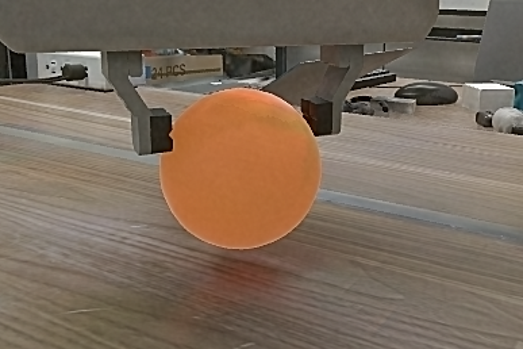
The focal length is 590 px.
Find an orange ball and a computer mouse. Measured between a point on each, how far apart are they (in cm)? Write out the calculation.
Orange ball: pixel (225, 179), depth: about 24.8 cm
Computer mouse: pixel (423, 98), depth: about 104.0 cm
Gap across the image: about 22.9 cm
Depth gap = 104.0 - 24.8 = 79.2 cm
Straight-line distance = sqrt(gap across the image^2 + depth gap^2) = sqrt(22.9^2 + 79.2^2) = 82.4 cm
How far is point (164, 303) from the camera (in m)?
0.253
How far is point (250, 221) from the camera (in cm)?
25.5
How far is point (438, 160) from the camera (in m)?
0.489
